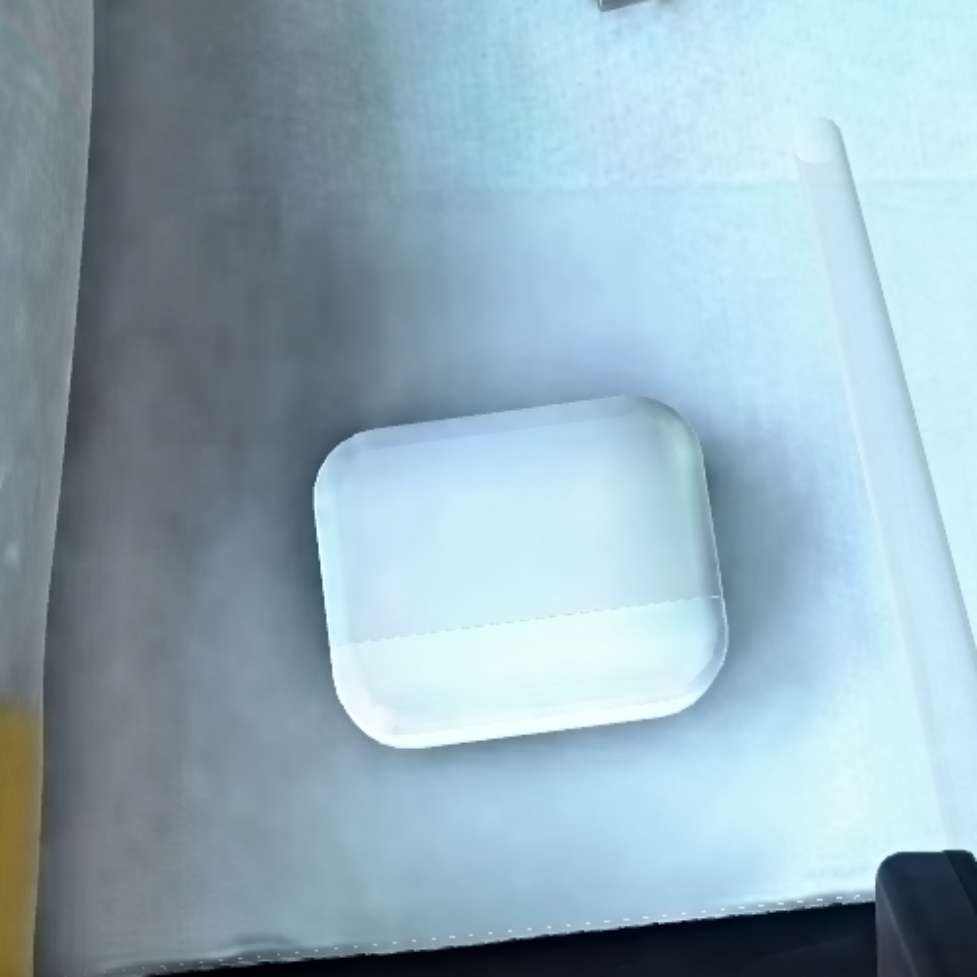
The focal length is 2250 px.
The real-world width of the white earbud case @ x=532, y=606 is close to 5.2 cm.
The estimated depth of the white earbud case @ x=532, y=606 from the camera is 29.8 cm.
